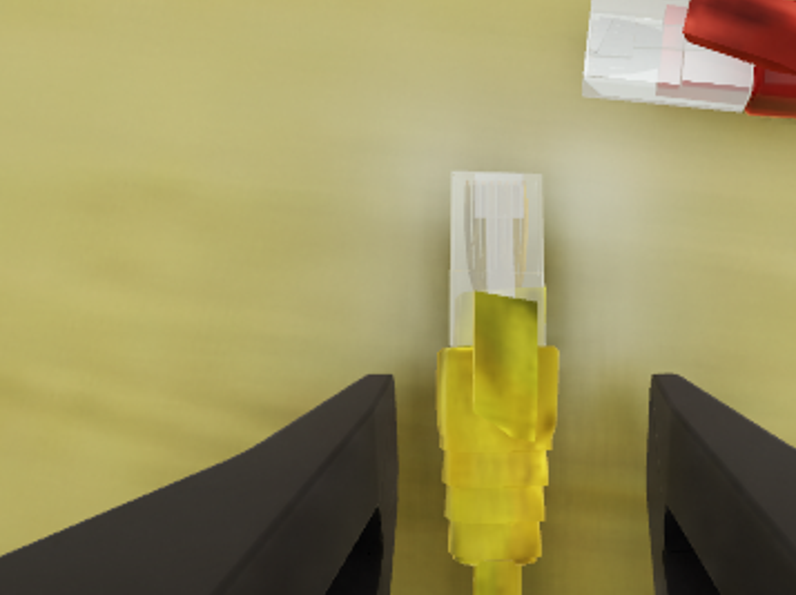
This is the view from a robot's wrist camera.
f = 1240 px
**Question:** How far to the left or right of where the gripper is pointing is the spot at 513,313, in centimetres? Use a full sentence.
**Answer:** The side-to-side move that centers the gripper on the spot at 513,313 is 0.1 cm left.

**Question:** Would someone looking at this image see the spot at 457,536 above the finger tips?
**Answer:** No.

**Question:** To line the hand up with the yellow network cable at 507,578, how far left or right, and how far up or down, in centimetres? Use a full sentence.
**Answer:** The sideways and vertical offset from the gripper's axis to the yellow network cable at 507,578 is 0.2 cm left and 2.4 cm down.

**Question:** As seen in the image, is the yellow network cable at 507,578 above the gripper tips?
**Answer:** No.

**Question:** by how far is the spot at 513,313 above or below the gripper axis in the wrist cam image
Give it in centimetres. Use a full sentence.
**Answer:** The up/down move of the end effector in its own frame that lines it up with the spot at 513,313 is 0.4 cm up.

